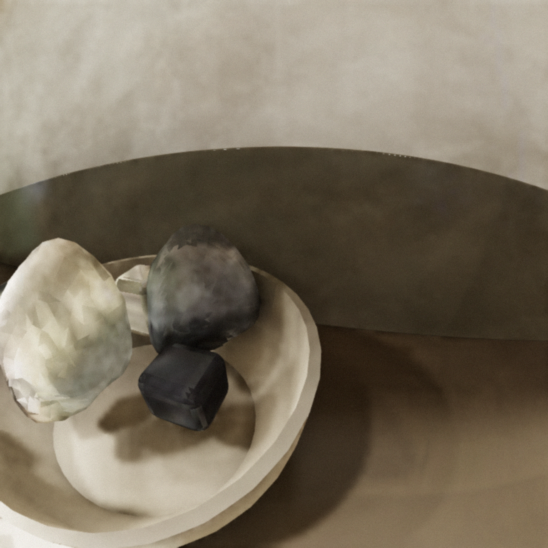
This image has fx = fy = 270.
[request] Find the distance between point column 72, row 464 and the camera. [centimetres] Round it. Number only.
[reply] 6
[request] please estimate depth for point column 221, row 359
[centimetres] Round it. Number only.
[reply] 7
[request] Checking: how far is point column 325, row 377 from my camera right now in centimetres? Round it. Number only.
[reply] 12
[request] Camera distance of point column 192, row 105 in centimetres? Round it. Number only.
[reply] 14
[request] I need to know: is point column 153, row 357 over 7 centimetres from the camera? Yes or no?
[reply] Yes.
[request] What's the depth to point column 155, row 177 in centimetres? Round it. Number only.
[reply] 15
[request] Tell me the distance from the viewpoint to point column 353, row 82. [centimetres] Round it. Number only.
[reply] 12
